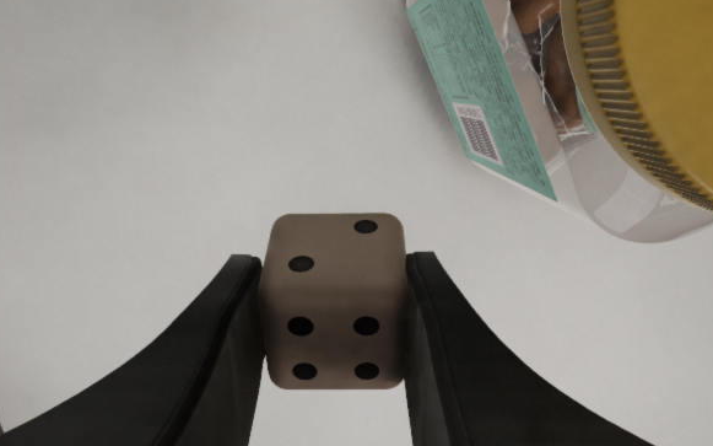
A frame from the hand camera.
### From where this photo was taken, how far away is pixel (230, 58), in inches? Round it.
9 inches.

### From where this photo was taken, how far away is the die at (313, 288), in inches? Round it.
4 inches.

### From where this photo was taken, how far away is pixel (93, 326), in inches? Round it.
10 inches.

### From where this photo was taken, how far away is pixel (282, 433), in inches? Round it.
11 inches.

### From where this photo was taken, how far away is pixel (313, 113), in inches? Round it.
10 inches.

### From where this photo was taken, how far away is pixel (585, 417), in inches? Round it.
3 inches.

